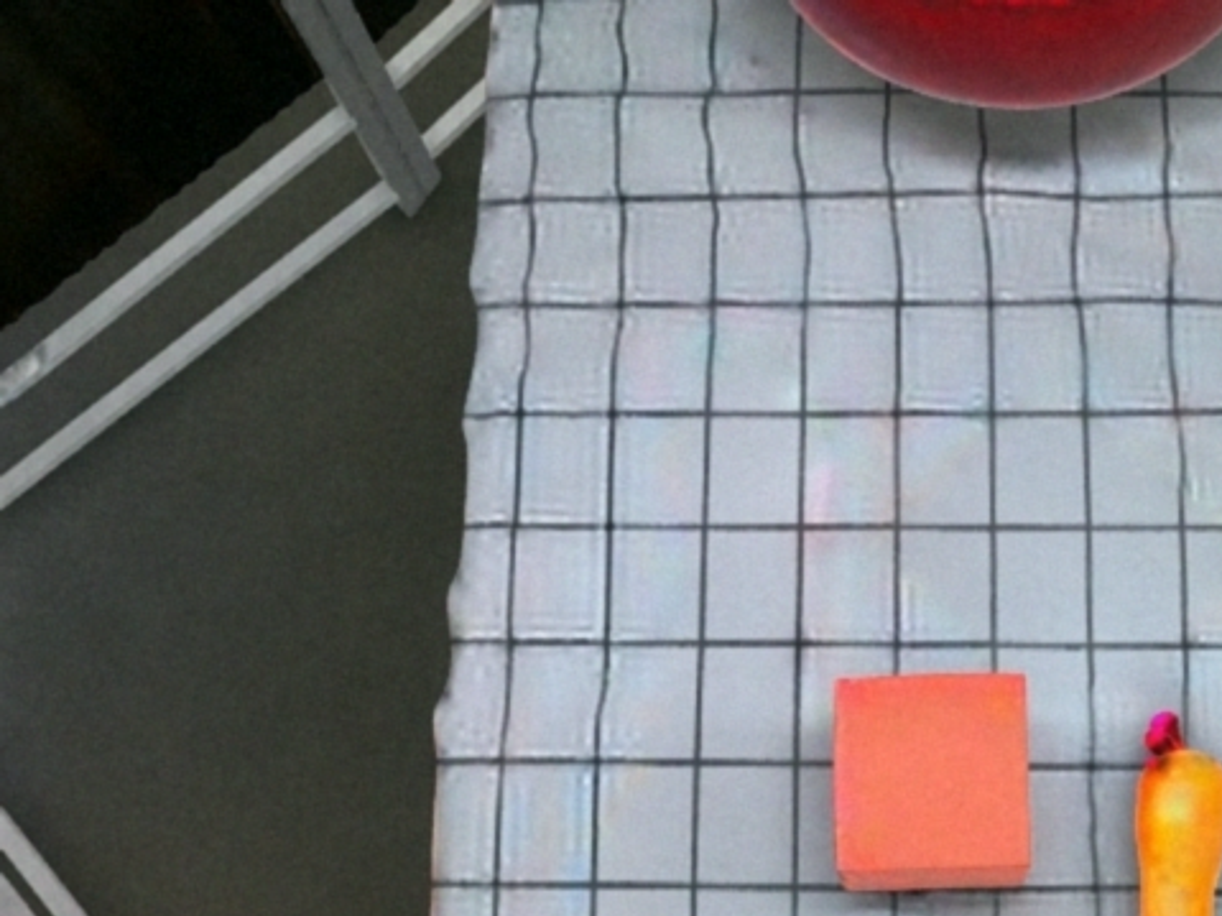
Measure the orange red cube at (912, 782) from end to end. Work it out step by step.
Real span ~ 6.9 cm
Edge pixels: (834, 782), (1028, 782)
Span in the image = 1028 - 834 = 194 px
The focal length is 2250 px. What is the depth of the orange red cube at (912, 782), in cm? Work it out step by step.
Distance from the camera = focal length * real span / span in the image = 2250 * 6.9 / 194 = 80.0 cm
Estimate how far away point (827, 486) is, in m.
0.904
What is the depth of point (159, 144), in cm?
144.2
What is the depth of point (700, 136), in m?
0.947
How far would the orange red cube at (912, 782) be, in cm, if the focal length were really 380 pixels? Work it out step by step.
Distance from the camera = focal length * real span / span in the image = 380 * 6.9 / 194 = 13.5 cm
